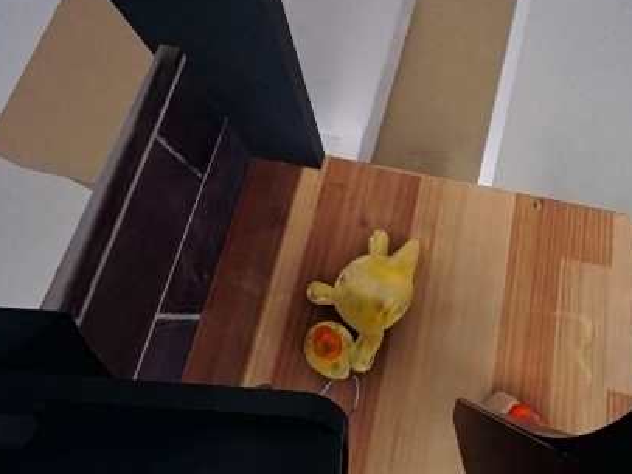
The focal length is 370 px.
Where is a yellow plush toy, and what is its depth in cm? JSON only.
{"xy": [365, 303], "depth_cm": 17.8}
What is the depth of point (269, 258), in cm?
22.2
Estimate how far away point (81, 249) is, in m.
0.123
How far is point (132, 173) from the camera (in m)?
0.133
